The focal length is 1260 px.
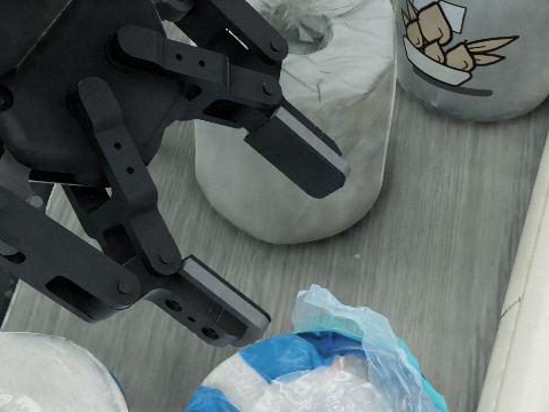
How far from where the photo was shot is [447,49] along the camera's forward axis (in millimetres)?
709

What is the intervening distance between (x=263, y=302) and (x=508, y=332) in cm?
12.9

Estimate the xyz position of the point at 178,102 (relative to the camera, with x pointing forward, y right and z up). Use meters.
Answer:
(0.437, -0.033, 0.036)

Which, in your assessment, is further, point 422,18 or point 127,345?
point 422,18

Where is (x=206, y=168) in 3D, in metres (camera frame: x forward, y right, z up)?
(0.684, -0.037, 0.020)

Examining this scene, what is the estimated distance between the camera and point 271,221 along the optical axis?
67.1cm

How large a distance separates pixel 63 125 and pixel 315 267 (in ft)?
0.96

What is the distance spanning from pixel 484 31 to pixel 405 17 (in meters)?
0.05

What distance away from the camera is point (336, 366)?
19.87 inches

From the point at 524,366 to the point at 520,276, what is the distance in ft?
0.92

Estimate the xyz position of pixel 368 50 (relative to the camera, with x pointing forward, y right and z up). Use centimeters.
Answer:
(62.7, 4.7, 7.7)

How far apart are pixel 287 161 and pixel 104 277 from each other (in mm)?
102

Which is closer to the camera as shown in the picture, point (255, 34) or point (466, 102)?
point (255, 34)

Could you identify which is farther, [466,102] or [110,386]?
[466,102]

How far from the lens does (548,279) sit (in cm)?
39.3

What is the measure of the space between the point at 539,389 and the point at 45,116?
17.7 centimetres

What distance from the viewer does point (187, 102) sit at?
0.44 metres

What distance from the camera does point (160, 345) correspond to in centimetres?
64.8

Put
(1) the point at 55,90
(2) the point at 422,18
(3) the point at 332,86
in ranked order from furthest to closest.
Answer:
(2) the point at 422,18 > (3) the point at 332,86 > (1) the point at 55,90

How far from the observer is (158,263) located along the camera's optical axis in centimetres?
41.0

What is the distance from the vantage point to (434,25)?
27.71 inches

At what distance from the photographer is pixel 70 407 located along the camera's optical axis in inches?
19.87

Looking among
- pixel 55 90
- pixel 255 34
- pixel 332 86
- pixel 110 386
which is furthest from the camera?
pixel 332 86
